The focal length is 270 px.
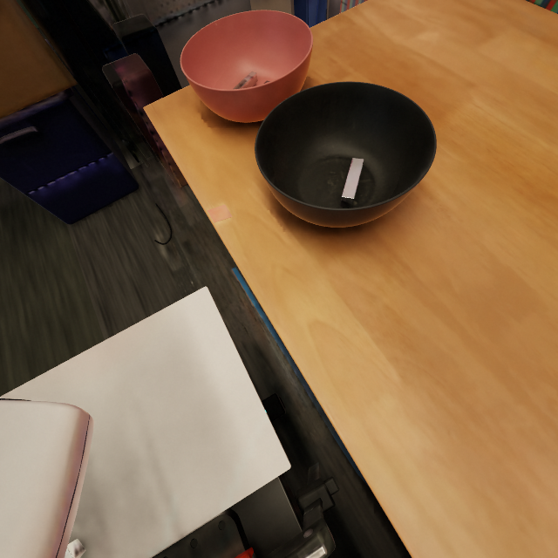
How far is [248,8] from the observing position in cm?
128.6

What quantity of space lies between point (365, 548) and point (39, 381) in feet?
3.016

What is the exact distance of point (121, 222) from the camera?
1289mm

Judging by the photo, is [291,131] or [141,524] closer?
[141,524]

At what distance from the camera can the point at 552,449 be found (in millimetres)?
201

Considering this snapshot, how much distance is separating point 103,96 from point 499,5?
1.356 meters

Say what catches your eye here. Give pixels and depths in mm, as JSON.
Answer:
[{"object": "short bar", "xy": [354, 180], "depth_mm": 294}, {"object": "pink bowl", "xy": [261, 37], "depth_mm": 392}, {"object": "black bowl", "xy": [297, 159], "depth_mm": 331}]

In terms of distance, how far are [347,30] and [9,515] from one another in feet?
2.039

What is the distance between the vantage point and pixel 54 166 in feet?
3.534

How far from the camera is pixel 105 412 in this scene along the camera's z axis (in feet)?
0.888

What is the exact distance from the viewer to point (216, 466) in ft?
0.792

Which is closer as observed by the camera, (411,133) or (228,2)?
(411,133)

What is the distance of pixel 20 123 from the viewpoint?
928mm

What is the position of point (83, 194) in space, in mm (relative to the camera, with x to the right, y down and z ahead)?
(-889, -382, 1222)

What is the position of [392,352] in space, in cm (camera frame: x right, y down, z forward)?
(10.2, 6.6, 24.0)

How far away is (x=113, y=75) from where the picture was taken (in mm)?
904

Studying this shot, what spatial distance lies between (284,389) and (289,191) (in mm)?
773

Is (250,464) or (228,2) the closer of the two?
(250,464)
